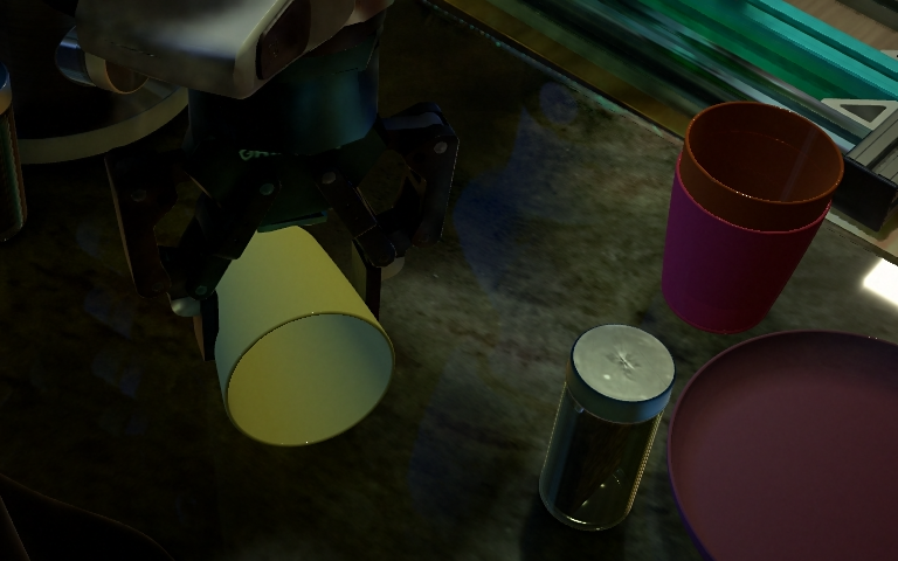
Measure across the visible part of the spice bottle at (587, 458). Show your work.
Real span ≈ 4.3 cm
Edge pixels: (547, 446), (641, 474)
Span in pixels = √((641 − 547)² + (474 − 446)²) = 98 px
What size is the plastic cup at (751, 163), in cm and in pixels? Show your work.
Real span ≈ 7.7 cm
Edge pixels: (684, 141), (834, 191)
Span in pixels = √((834 − 684)² + (191 − 141)²) = 158 px
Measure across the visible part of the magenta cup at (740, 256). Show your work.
Real span ≈ 6.5 cm
Edge pixels: (666, 231), (792, 274)
Span in pixels = √((792 − 666)² + (274 − 231)²) = 133 px
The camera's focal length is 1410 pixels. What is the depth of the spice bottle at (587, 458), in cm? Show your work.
Distance = focal length × real span ÷ span in pixels = 1410 × 4.3 ÷ 98 = 61.9 cm
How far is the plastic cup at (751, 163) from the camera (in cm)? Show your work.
Distance = focal length × real span ÷ span in pixels = 1410 × 7.7 ÷ 158 = 68.7 cm
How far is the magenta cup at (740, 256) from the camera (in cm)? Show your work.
Distance = focal length × real span ÷ span in pixels = 1410 × 6.5 ÷ 133 = 68.9 cm
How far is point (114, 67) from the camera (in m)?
0.719
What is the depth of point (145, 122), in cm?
77.1
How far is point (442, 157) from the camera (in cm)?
58.6
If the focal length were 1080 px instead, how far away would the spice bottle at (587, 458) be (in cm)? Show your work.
Distance = focal length × real span ÷ span in pixels = 1080 × 4.3 ÷ 98 = 47.4 cm
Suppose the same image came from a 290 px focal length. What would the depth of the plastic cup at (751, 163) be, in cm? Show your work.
Distance = focal length × real span ÷ span in pixels = 290 × 7.7 ÷ 158 = 14.1 cm
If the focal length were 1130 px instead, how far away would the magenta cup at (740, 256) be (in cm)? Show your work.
Distance = focal length × real span ÷ span in pixels = 1130 × 6.5 ÷ 133 = 55.2 cm
